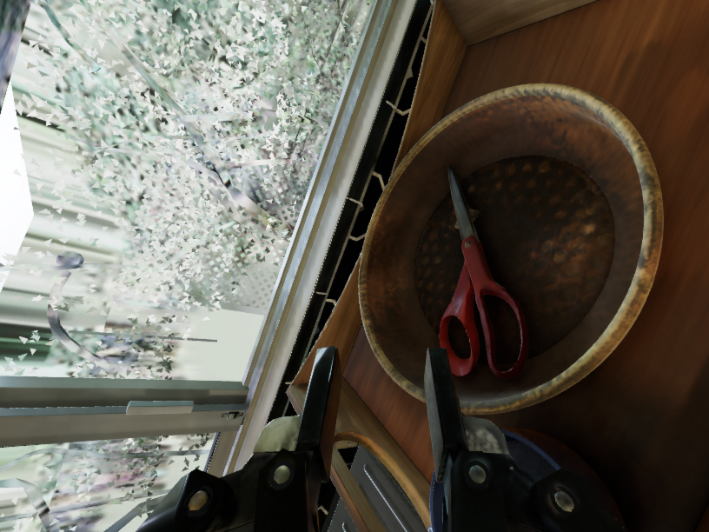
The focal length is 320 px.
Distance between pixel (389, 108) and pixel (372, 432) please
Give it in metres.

0.439

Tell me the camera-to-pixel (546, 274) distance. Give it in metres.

0.227

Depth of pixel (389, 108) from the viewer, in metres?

0.479

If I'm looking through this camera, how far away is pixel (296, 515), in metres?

0.072

